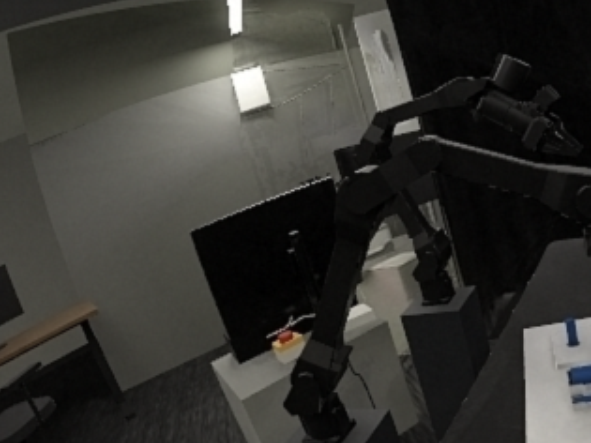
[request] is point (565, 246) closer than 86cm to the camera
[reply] No
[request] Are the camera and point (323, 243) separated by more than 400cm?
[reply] No
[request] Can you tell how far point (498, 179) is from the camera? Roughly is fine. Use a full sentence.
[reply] From the viewpoint of this photo, point (498, 179) is 51cm away.
